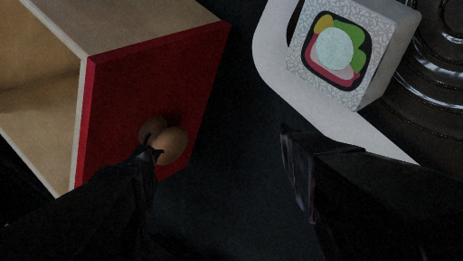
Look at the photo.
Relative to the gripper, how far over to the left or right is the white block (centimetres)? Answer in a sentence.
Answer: Taken left-right from the claw, the white block is located 5.1 centimetres right.
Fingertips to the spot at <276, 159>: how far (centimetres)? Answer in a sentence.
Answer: The gap from the gripper tips to the spot at <276, 159> is around 14.1 centimetres.
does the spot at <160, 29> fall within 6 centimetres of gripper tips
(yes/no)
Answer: No
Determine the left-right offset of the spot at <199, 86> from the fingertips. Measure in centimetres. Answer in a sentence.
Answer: The horizontal offset in the image from the tool tip to the spot at <199, 86> is 0.4 centimetres left.
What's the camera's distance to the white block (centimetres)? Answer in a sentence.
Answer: The white block sits 16.9 centimetres from the camera.
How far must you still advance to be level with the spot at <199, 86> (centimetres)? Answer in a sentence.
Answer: The axial distance from the jaws to the spot at <199, 86> is 12.2 centimetres.
